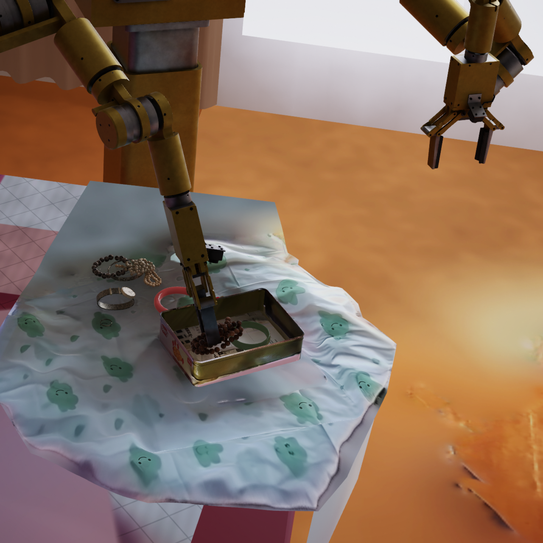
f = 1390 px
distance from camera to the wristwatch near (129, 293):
2.35 m
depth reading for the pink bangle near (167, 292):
2.40 m
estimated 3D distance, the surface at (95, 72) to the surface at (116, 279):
0.43 m
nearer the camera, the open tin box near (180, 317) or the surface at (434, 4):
the open tin box near (180, 317)
